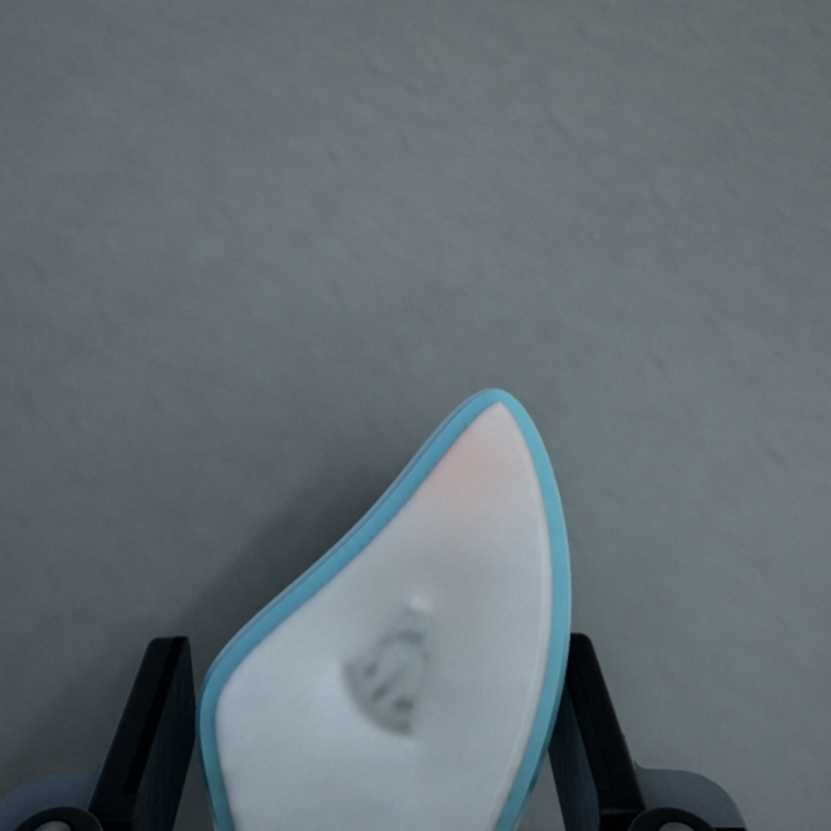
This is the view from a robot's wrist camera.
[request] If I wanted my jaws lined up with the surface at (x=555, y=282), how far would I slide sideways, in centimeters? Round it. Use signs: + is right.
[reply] +5
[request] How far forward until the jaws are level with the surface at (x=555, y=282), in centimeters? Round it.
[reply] 9
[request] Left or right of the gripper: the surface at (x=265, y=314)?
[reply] left
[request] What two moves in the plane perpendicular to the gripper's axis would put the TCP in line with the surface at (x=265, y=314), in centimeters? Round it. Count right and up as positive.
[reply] (-3, +3)
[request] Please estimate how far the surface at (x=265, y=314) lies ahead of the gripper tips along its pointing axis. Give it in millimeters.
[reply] 89
